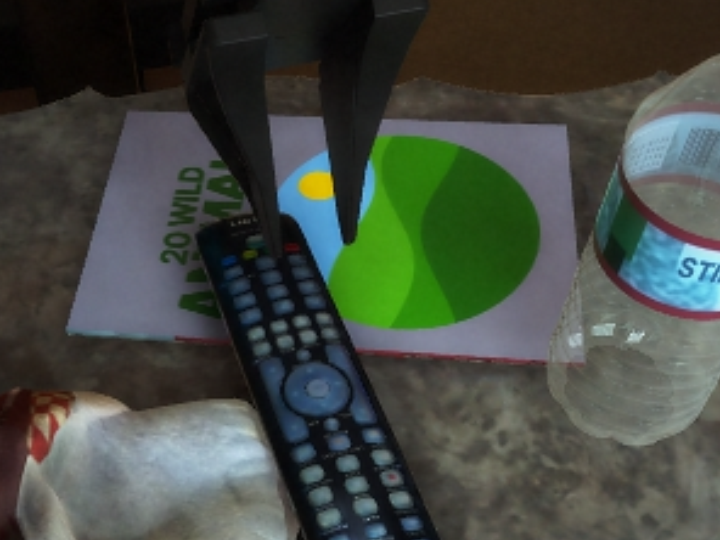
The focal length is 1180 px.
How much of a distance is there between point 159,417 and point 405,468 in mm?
98

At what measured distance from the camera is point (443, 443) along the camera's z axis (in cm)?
49.5

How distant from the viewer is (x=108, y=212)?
576 mm

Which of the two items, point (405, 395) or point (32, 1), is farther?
point (32, 1)

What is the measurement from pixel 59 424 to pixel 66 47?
1.573 feet

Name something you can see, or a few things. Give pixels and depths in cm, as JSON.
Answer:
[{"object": "black remote control", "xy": [353, 443], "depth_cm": 46.3}, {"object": "clear plastic water bottle", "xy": [709, 152], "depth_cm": 37.7}]

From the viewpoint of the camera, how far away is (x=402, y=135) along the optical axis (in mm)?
617

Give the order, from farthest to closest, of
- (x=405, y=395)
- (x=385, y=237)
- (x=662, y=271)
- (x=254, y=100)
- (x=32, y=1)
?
(x=32, y=1) → (x=385, y=237) → (x=405, y=395) → (x=254, y=100) → (x=662, y=271)

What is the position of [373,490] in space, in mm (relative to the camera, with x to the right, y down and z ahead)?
(5, 83, 451)

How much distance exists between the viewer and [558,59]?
1.586 meters

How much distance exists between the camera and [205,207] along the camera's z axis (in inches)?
22.77

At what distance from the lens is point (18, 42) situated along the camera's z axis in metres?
1.303

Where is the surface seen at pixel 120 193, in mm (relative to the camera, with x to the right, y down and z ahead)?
(-120, -39, 585)

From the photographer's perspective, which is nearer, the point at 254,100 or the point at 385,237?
the point at 254,100

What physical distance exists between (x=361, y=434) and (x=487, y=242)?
13.8 cm

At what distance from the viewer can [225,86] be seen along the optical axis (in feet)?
1.401

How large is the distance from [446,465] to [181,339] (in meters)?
0.130

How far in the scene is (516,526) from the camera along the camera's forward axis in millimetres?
470
